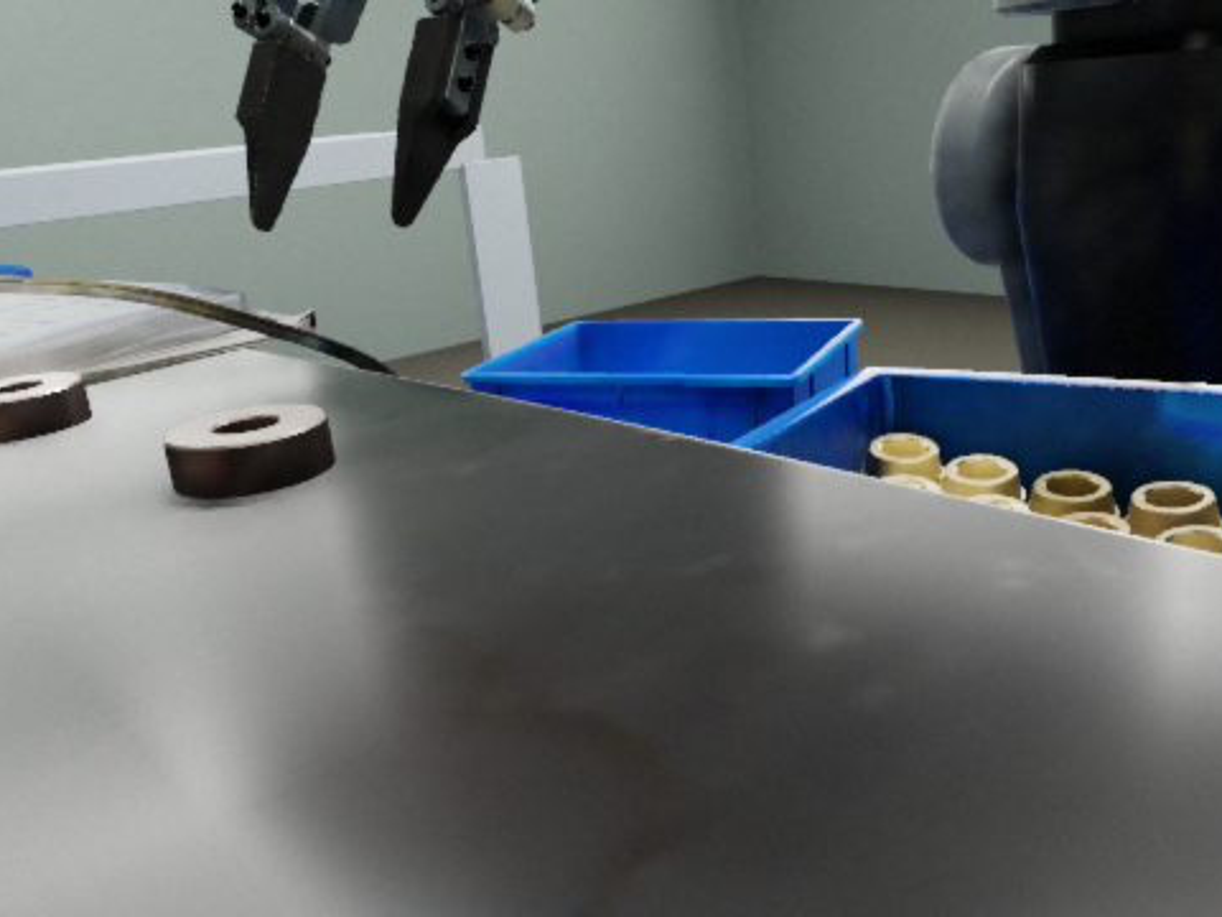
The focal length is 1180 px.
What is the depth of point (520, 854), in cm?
13.9
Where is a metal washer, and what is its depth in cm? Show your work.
Position in the image: (255, 449)
Opposite edges: (168, 467), (330, 435)
Apparent size = sqrt((330 - 168)**2 + (467 - 435)**2) = 165 px
True size ~ 3.9 cm
Distance from the camera = focal length * true size / apparent size = 1180 * 3.9 / 165 = 27.9 cm
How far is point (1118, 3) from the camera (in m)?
0.65
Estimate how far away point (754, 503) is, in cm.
24.8
